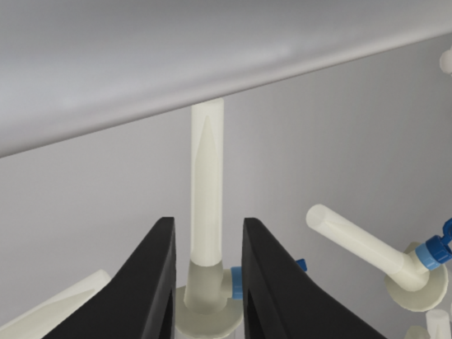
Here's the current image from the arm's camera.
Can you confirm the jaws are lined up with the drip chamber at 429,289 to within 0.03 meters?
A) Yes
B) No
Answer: B
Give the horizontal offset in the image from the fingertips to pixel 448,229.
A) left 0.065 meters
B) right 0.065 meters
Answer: B
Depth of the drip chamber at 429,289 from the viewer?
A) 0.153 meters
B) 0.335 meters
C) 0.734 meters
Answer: A
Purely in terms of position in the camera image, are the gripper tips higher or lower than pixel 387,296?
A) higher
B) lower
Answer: A
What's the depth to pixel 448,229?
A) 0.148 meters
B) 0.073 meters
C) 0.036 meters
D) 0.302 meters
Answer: A
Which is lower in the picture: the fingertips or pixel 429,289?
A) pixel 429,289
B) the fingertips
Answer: A
